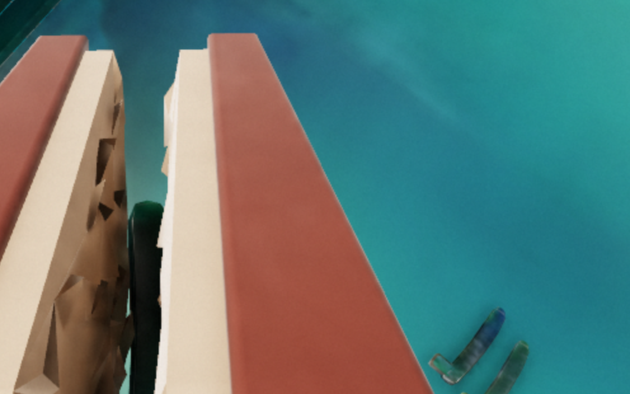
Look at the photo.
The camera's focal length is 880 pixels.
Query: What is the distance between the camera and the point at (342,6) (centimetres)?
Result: Close to 26 centimetres.
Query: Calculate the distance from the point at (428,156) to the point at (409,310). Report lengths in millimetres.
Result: roughly 42 millimetres
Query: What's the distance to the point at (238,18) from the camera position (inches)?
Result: Approximately 10 inches.
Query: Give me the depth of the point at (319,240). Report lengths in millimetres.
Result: That's 34 millimetres.
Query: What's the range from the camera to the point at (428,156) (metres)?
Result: That's 0.25 metres.
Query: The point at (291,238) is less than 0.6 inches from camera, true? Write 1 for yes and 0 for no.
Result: 0
